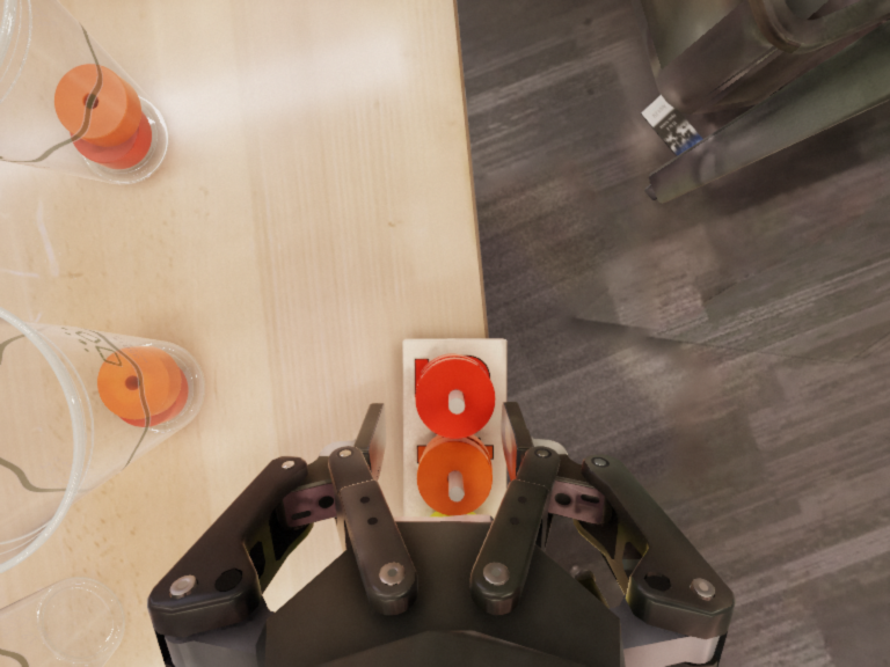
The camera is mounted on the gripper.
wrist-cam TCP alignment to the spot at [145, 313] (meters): 0.166 to the left, then 0.033 up
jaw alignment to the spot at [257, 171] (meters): 0.103 to the left, then 0.107 up
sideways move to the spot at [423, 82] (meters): 0.011 to the left
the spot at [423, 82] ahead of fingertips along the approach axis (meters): 0.093
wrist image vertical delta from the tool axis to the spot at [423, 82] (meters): 0.152 up
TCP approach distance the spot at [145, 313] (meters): 0.055
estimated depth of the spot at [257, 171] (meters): 0.241
